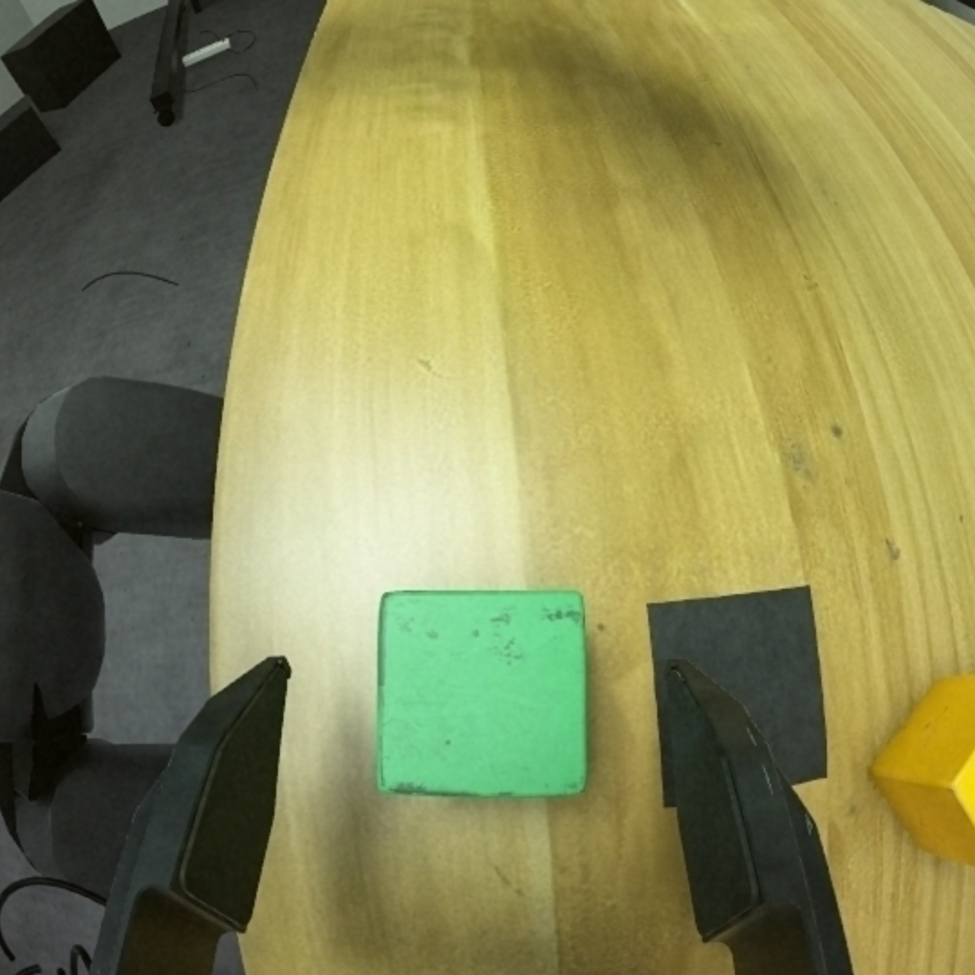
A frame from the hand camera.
Prompt: The spot at pixel (x=818, y=208) right of the gripper? True or false?
Response: true

Prompt: gap between jaw tips and the spot at pixel (x=726, y=685)?
Response: approx. 3.0 inches

Prompt: Along the gripper's pointing direction, would the spot at pixel (x=818, y=208) lie beyond a 9.8 inches advance? True or false?
Response: false

Prompt: What's the fingertip-to-target distance if the target is the spot at pixel (x=109, y=795)?
Response: approx. 10.2 inches

